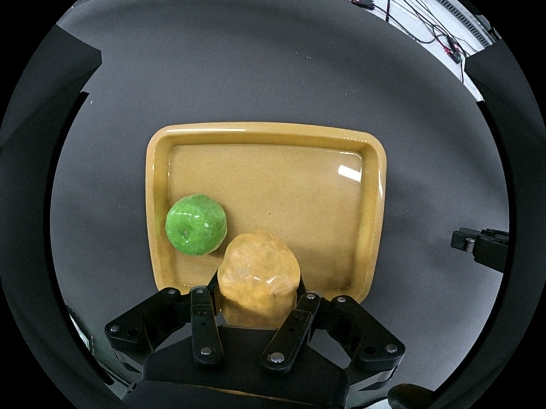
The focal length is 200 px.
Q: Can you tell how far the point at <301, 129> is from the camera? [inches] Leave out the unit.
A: 8.9
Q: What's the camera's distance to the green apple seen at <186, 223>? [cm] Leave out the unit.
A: 19.5
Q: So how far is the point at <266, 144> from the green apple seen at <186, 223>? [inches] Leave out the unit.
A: 5.7
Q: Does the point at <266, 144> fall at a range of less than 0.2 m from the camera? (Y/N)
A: N
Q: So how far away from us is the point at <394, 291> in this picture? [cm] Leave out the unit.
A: 29.6
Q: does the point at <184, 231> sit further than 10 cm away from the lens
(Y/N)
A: Y
